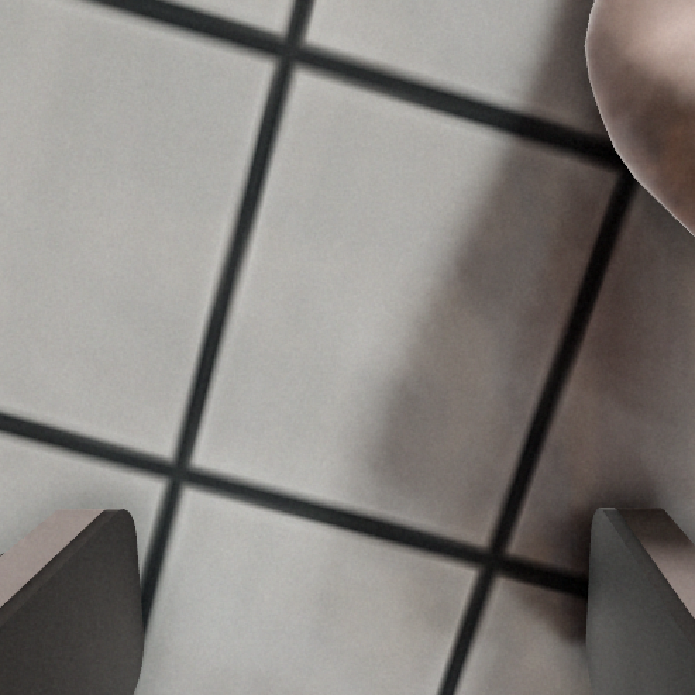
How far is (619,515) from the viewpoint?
8.0cm

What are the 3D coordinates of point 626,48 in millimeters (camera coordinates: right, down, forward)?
(20, -22, 56)

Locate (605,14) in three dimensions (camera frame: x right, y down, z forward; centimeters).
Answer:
(2.0, -2.5, 5.8)

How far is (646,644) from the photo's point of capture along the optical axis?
0.066 meters

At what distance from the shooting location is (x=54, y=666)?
7.1cm

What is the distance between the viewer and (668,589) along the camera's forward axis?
0.210ft

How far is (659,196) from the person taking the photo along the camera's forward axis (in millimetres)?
58

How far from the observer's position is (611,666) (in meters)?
0.078

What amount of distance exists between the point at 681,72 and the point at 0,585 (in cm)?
6.8

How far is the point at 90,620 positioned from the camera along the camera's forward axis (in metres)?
0.079

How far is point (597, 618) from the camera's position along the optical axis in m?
0.084

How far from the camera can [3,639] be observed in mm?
63

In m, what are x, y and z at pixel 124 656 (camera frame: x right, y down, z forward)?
(-0.024, 0.034, 0.087)
